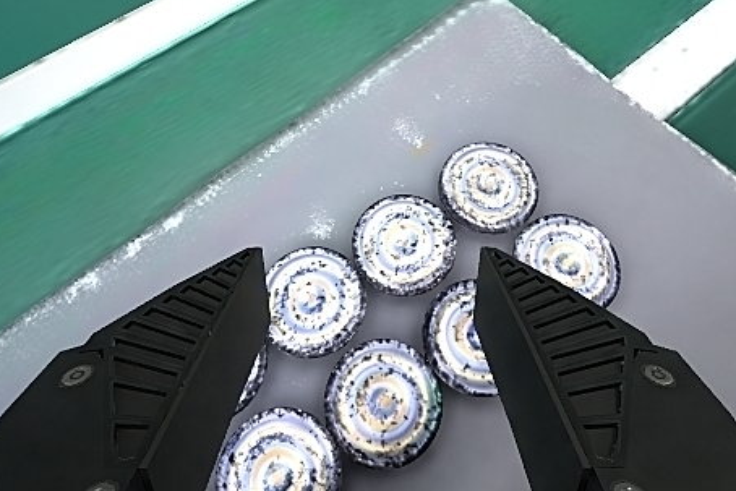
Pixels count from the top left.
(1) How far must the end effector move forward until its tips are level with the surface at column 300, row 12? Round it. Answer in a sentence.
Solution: The forward offset of the surface at column 300, row 12 from the gripper's fingertips along the gripper's pointing direction is 18 cm.
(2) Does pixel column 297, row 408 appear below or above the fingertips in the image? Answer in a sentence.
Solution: In the image, pixel column 297, row 408 is below the fingertips.
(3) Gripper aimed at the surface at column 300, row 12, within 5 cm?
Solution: no
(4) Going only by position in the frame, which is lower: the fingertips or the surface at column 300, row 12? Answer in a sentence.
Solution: In the frame, the fingertips appear lower than the surface at column 300, row 12.
